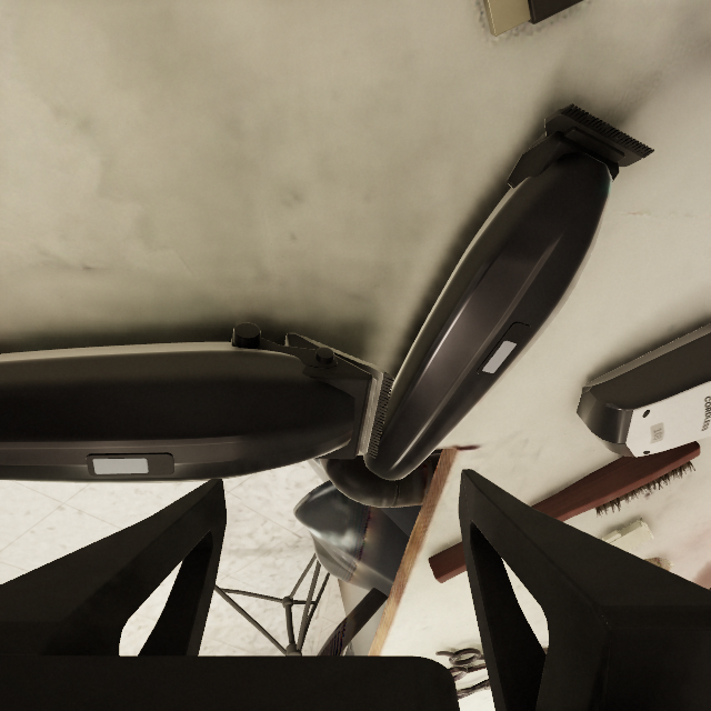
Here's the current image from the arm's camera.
If you measured from the camera, how much farther would the brown cleaning brush near (598, 496) be than the black trimmer near (556, 197)?
0.139 metres.
From this vantage point, how far off is the black clipper near (46, 416)?
0.168 metres.
How much is the distance from point (418, 617) to the cream guard comb near (631, 540)?
0.159 metres.
Would the cream guard comb near (631, 540) be farther from the viewpoint than the scissors near (466, 671)?
No.
From the camera's point of view, how much farther is point (418, 617) than the hair clipper near (659, 403)?
0.143 metres.
Ranking point (263, 378) and point (138, 107) by distance from the camera, which comes out farther?
Point (263, 378).
Point (469, 319) vs point (269, 636), which is nearer the lens?
Point (469, 319).
Determine the distance from the brown cleaning brush near (598, 496) to the scissors near (466, 671).
0.242 metres.
